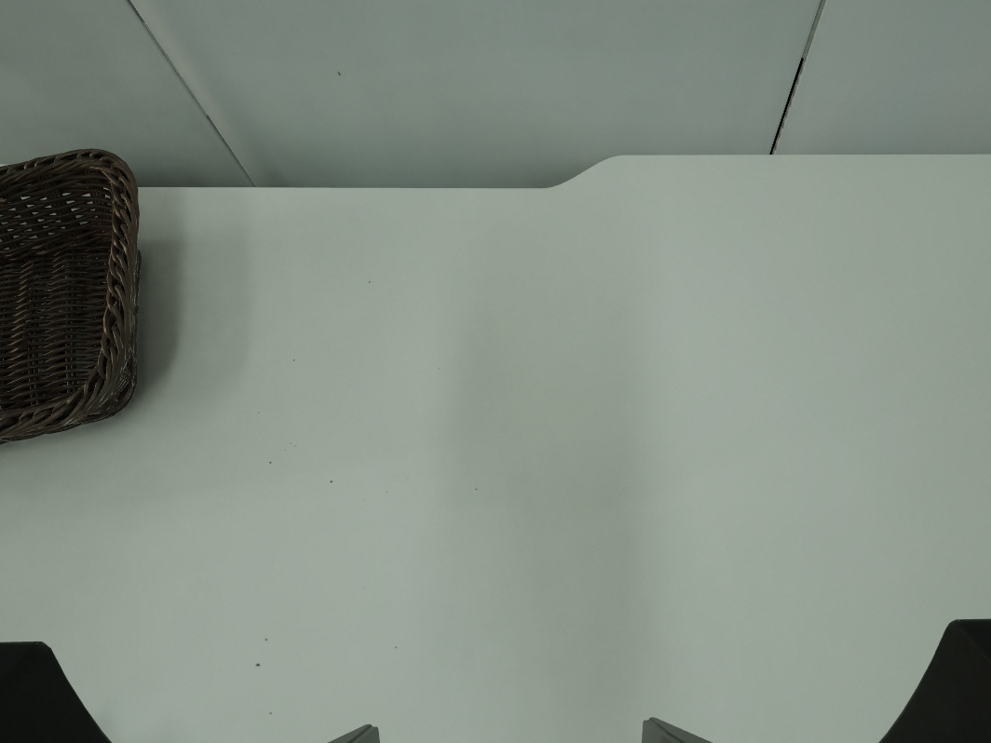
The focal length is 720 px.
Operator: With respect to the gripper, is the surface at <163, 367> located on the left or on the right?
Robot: left
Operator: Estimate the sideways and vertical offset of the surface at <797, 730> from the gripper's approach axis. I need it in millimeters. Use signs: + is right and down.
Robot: (+145, +181)
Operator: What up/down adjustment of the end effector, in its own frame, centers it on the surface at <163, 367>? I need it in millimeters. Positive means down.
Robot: +63
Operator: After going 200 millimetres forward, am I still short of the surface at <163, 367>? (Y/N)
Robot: Y
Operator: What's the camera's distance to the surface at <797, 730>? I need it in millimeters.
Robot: 357
